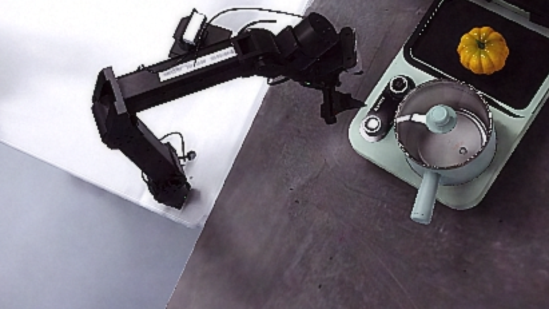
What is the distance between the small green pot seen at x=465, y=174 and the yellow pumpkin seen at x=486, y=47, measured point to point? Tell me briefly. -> Best guess: 0.23 m.
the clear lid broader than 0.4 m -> No.
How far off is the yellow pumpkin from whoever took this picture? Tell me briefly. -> Roughly 1.87 m from the viewpoint.
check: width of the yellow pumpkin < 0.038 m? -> No.
